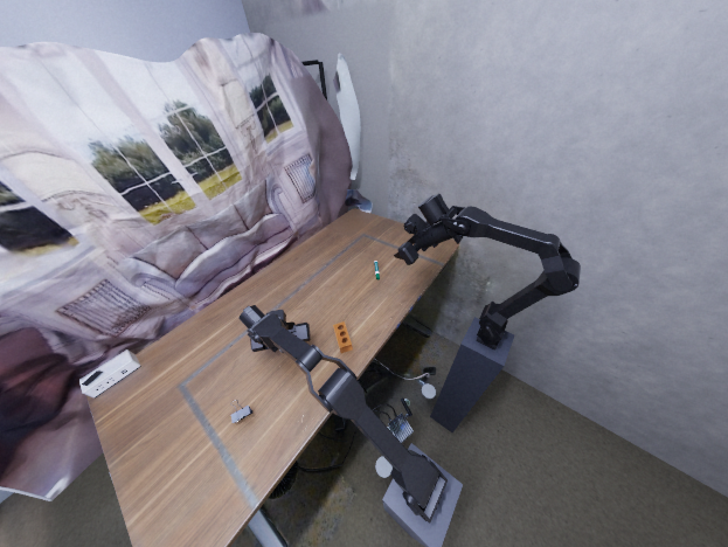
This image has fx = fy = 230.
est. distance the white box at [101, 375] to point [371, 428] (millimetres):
952
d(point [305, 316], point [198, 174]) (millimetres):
631
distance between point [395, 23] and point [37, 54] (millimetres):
1050
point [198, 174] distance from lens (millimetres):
789
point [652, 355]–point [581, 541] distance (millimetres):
880
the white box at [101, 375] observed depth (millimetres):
774
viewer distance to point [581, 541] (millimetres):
1055
